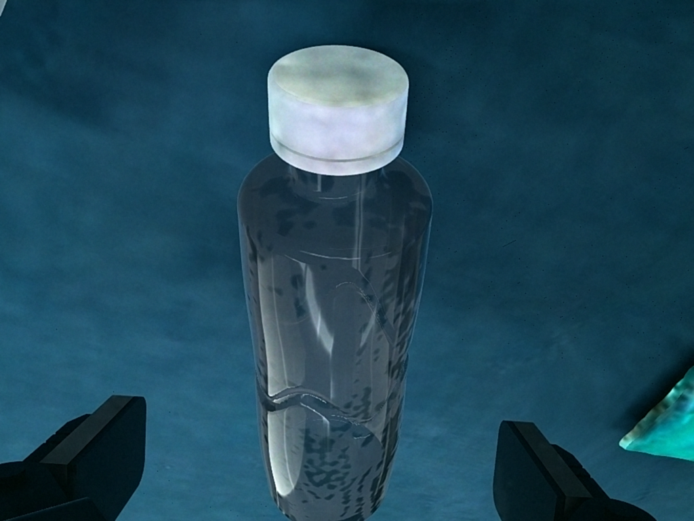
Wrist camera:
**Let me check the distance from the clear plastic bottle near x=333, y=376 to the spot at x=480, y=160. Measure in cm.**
7.7 cm

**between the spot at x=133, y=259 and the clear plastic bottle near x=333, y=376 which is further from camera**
The spot at x=133, y=259

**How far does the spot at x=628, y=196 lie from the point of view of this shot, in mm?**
182 mm

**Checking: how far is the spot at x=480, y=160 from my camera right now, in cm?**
17.5 cm

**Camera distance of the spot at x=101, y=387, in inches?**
10.4 in

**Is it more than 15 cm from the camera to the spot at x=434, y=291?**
Yes

